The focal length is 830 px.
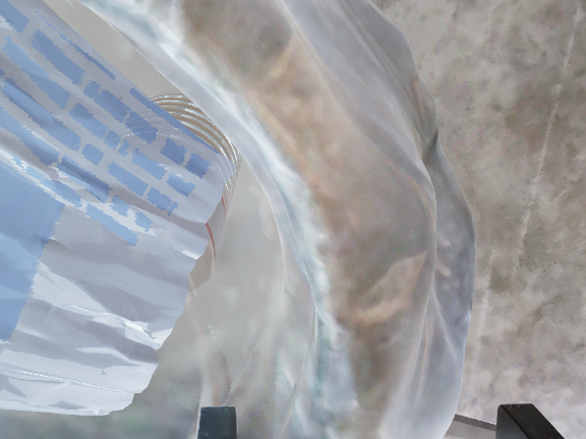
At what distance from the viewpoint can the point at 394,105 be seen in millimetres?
219

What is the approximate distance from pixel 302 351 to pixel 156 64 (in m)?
0.081

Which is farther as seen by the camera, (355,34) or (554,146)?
(554,146)

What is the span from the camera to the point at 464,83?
1.363ft

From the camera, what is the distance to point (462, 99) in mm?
418

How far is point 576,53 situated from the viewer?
0.408m

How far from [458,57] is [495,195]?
0.250 feet

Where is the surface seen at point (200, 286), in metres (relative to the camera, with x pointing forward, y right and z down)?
(0.285, -0.032, 0.023)

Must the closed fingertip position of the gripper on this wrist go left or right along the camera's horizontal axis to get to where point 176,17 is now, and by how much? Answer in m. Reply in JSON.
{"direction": "left", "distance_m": 0.034}

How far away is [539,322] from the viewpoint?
18.25 inches

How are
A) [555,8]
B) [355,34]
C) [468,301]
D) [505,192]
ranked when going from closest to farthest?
[355,34] → [468,301] → [555,8] → [505,192]

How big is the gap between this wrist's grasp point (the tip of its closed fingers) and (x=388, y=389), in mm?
13

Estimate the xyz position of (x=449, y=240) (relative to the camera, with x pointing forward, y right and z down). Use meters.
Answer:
(0.240, 0.045, 0.006)

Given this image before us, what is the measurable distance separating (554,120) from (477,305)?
4.29 inches

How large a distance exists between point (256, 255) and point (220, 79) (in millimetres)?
157

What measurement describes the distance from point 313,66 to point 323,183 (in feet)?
0.075

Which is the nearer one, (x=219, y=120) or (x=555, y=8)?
(x=219, y=120)

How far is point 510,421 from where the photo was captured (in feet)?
0.520

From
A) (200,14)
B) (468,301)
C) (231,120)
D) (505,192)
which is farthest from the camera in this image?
(505,192)

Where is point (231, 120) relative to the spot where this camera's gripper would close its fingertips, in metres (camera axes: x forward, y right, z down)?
(0.000, -0.026, -0.066)

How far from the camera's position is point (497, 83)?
415mm

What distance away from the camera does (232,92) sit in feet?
0.476

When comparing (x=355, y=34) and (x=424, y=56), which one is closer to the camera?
(x=355, y=34)

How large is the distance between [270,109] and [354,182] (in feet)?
0.087

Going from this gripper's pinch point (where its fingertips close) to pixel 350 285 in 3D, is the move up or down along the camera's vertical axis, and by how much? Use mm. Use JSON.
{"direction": "up", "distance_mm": 33}

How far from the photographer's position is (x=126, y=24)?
152 mm

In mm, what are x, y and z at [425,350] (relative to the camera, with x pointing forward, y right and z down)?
(200, 32, 31)
